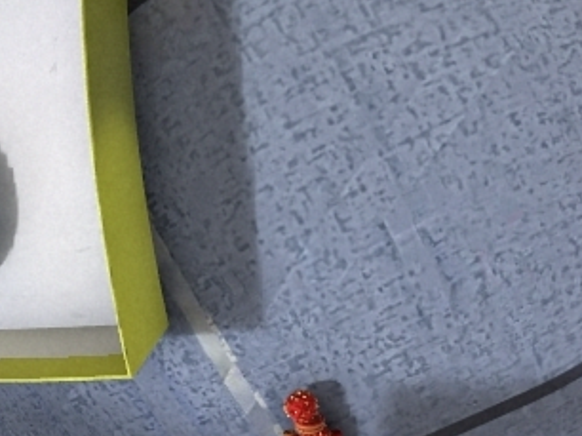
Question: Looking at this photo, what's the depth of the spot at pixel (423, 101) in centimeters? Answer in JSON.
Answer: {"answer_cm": 11.8}

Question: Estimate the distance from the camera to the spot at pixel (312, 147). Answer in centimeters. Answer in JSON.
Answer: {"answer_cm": 12.4}

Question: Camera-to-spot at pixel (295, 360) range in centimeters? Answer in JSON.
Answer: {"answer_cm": 13.5}

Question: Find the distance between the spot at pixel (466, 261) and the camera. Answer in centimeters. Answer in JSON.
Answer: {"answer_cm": 12.4}

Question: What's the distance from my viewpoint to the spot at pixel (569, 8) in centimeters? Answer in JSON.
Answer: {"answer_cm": 10.8}

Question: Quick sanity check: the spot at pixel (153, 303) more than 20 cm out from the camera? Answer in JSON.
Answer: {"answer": false}

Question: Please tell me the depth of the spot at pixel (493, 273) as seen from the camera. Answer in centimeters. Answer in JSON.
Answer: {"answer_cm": 12.4}

